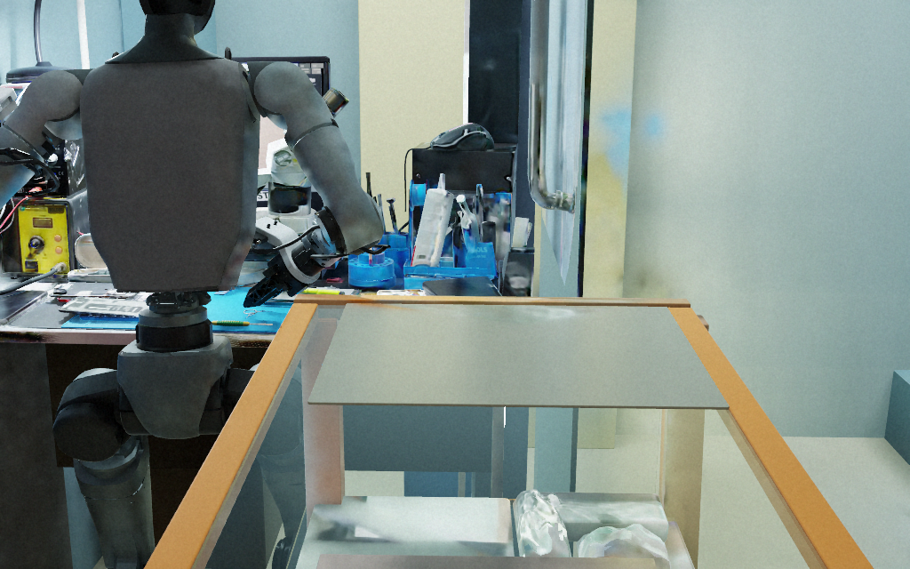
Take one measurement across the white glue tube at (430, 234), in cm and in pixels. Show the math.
Real span ≈ 13.9 cm
Edge pixels: (422, 273), (441, 189)
Apparent span = √((441 − 422)² + (273 − 189)²) = 86 px
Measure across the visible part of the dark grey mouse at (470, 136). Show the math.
Real span ≈ 9.2 cm
Edge pixels: (436, 136), (491, 136)
Apparent span = 491 − 436 = 55 px
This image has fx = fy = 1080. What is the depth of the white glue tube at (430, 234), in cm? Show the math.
Depth = focal length × real span ÷ apparent span = 1080 × 13.9 ÷ 86 = 174.6 cm
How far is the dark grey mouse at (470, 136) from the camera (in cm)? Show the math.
Depth = focal length × real span ÷ apparent span = 1080 × 9.2 ÷ 55 = 180.7 cm
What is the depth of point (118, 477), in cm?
146.5
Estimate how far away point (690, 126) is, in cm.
278.0
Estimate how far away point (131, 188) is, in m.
1.317
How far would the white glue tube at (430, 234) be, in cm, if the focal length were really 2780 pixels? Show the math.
Depth = focal length × real span ÷ apparent span = 2780 × 13.9 ÷ 86 = 449.3 cm
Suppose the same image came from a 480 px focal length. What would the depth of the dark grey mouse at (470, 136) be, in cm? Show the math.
Depth = focal length × real span ÷ apparent span = 480 × 9.2 ÷ 55 = 80.3 cm
